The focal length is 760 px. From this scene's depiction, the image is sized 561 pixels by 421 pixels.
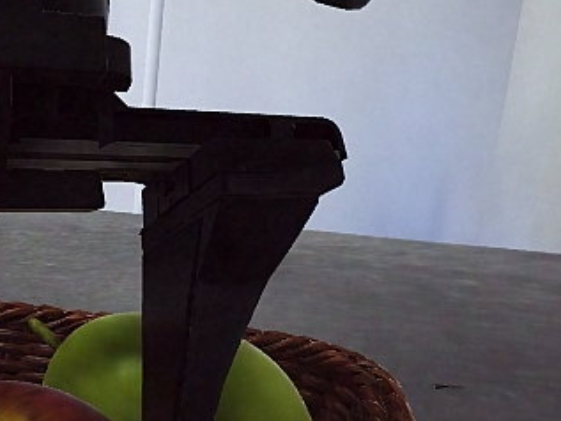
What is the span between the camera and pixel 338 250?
0.678 metres

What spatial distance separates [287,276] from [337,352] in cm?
31.9

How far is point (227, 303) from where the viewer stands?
0.511ft

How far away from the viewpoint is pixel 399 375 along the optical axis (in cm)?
41.9

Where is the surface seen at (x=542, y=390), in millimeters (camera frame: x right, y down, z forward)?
(136, 95, 424)

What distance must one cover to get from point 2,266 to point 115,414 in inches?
14.55

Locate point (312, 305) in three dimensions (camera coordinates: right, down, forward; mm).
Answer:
(20, 64, 520)

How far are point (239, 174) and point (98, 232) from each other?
0.526 meters

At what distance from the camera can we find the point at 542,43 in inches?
44.84

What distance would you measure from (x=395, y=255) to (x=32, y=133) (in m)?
0.546

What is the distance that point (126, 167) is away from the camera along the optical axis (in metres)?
0.165

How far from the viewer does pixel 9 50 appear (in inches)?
5.24

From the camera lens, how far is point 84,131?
164 mm

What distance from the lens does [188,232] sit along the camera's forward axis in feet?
0.526

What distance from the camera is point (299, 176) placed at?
0.498ft

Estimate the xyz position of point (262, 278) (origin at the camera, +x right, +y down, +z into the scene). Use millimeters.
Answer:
(-4, 14, 159)

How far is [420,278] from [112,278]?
24.4cm
